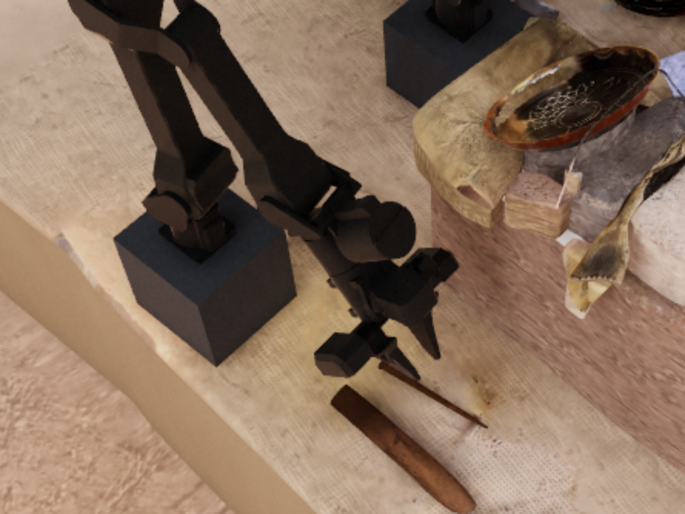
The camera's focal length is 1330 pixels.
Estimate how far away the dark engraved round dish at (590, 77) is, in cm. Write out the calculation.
Actual size: about 19.9 cm
Edges: (491, 139), (657, 57)
Size in the image = sqrt((657 - 491)^2 + (139 - 57)^2) = 185 px
Depth = focal length * actual size / size in the image = 1330 * 19.9 / 185 = 143.1 cm
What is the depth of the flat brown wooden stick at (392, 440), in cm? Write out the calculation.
Actual size: about 21.6 cm
Edges: (338, 391), (471, 512)
Size in the image = sqrt((471 - 338)^2 + (512 - 391)^2) = 180 px
Depth = focal length * actual size / size in the image = 1330 * 21.6 / 180 = 159.6 cm
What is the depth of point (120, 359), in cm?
186.7
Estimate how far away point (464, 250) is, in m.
1.590
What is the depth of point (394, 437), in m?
1.573
